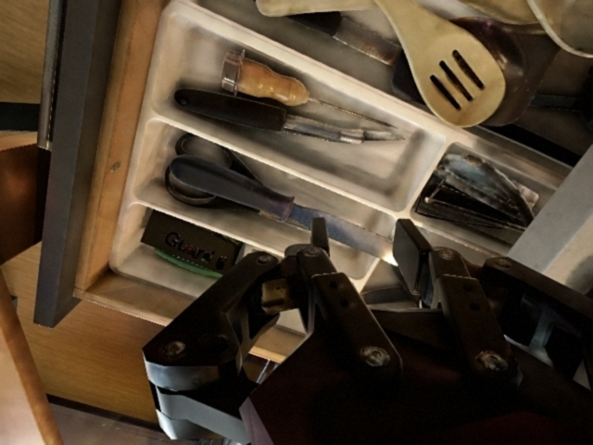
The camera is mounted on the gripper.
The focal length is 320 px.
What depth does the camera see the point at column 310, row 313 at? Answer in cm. approx. 10.6 centimetres
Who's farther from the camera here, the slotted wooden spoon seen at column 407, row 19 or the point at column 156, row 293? the point at column 156, row 293
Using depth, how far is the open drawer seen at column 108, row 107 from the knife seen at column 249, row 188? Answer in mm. approx. 139 millimetres
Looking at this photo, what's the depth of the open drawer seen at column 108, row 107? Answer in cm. approx. 25.9 centimetres
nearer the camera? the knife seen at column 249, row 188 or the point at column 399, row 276 the knife seen at column 249, row 188
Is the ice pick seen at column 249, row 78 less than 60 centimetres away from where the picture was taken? yes
